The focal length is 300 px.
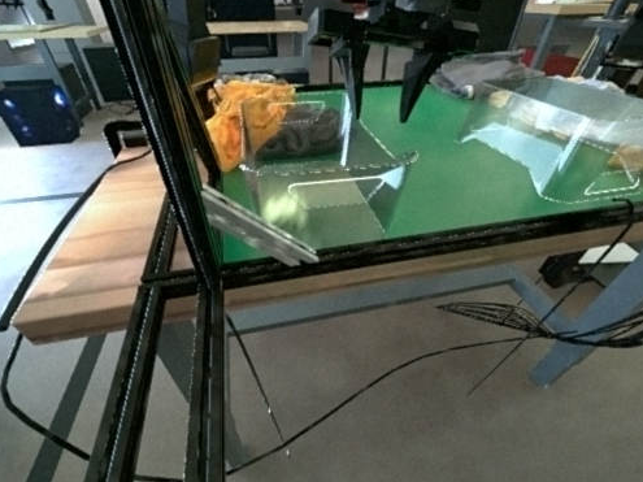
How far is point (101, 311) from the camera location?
0.884 ft

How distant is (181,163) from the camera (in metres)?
0.200

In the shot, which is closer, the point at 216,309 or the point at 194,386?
the point at 194,386

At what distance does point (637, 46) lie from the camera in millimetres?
631

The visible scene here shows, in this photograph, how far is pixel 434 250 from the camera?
0.338 meters

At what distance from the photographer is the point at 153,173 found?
1.572 ft

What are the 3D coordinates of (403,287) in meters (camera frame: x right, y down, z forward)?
(0.280, 0.164, 1.053)

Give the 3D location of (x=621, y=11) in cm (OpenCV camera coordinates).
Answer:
(96.8, -74.5, 102.5)

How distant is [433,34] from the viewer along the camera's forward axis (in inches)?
13.28

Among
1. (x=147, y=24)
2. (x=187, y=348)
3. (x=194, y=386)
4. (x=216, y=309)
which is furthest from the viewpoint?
(x=187, y=348)

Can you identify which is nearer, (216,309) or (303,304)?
(216,309)

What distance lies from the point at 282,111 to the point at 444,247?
0.357m

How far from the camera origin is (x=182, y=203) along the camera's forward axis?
0.699 feet

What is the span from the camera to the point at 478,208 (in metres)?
0.411

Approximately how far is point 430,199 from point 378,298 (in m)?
0.639

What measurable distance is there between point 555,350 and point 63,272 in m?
1.281

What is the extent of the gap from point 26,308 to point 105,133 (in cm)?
40.7
